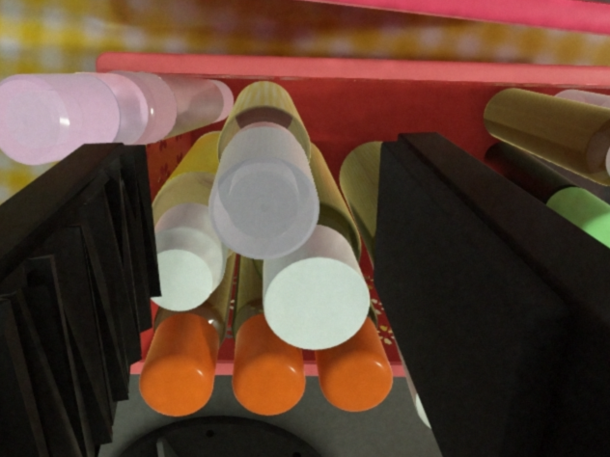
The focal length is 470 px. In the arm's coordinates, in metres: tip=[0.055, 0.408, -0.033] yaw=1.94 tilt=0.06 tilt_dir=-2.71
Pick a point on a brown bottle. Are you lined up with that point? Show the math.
Brown bottle: pixel (558, 138)
Where the gripper would land: (264, 183)
Error right in the image ~ 0.111 m
Error up in the image ~ -0.011 m, after correcting for the viewing angle (in raw pixels, the point is above the landing spot)
Image right, in the arm's axes = (cos(yaw), sin(yaw)) = (cos(1.94), sin(1.94)) = (-0.361, 0.933)
Image up, in the arm's axes = (-sin(yaw), cos(yaw)) = (-0.933, -0.361)
Move = error right * image right + error up * image up = 0.111 * (-0.361, 0.933) + (-0.011) * (-0.933, -0.361) = (-0.030, 0.108) m
Target = tip + move = (0.055, 0.408) + (-0.030, 0.108) = (0.025, 0.516) m
Distance to move = sqrt((-0.030)**2 + 0.108**2) = 0.112 m
Lined up (within 0.02 m)? 0.112 >= 0.02, so no
